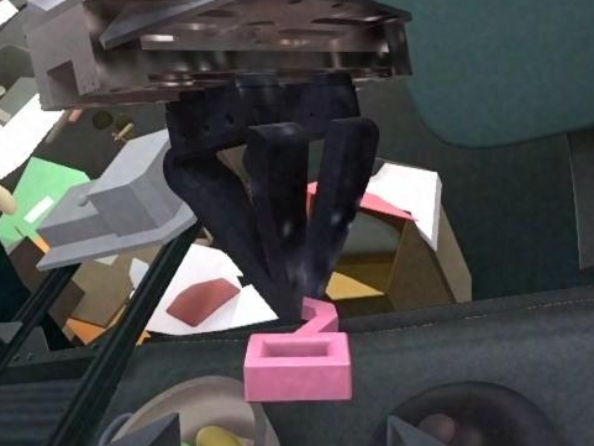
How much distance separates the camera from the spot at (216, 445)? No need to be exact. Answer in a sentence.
From where the picture was taken, the spot at (216, 445) is about 17 inches away.
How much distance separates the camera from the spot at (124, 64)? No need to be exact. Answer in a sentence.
From where the picture was taken, the spot at (124, 64) is about 7 inches away.
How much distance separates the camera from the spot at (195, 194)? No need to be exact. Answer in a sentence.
From where the picture was taken, the spot at (195, 194) is about 9 inches away.
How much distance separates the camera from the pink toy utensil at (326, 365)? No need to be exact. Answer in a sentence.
From where the picture was taken, the pink toy utensil at (326, 365) is about 7 inches away.
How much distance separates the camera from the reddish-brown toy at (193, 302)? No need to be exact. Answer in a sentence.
From where the picture was taken, the reddish-brown toy at (193, 302) is about 41 inches away.
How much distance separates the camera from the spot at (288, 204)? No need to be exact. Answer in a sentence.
From where the picture was taken, the spot at (288, 204) is about 8 inches away.
